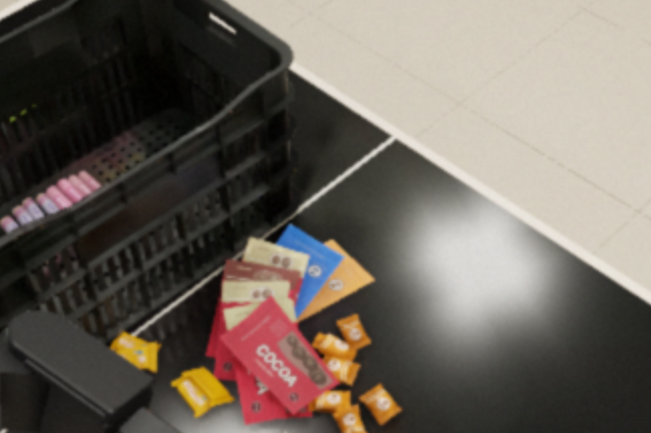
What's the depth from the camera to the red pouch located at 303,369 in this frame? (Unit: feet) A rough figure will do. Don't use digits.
Five feet
